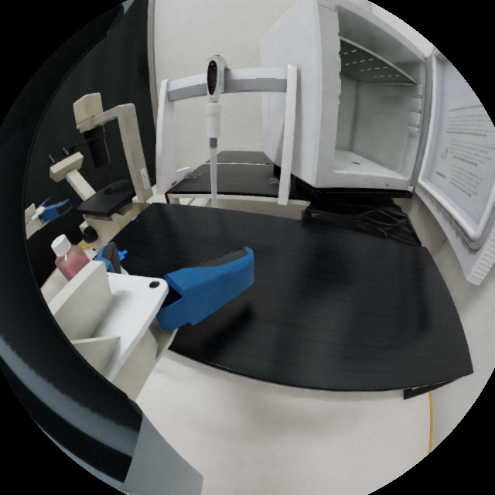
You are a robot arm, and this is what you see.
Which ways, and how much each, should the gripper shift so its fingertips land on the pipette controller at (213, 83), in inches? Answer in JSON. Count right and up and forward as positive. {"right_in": 0.3, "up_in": 8.6, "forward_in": 6.6}
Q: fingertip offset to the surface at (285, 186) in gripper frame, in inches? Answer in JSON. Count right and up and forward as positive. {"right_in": 5.1, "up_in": 1.1, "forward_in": 6.5}
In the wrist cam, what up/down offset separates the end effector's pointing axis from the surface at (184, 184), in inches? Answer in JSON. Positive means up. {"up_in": 0.6}
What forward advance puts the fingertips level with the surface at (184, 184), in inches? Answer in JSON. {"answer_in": 10.6}
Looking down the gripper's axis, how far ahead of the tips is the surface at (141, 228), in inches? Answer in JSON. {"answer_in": 3.6}
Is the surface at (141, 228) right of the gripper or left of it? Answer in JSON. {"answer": "left"}
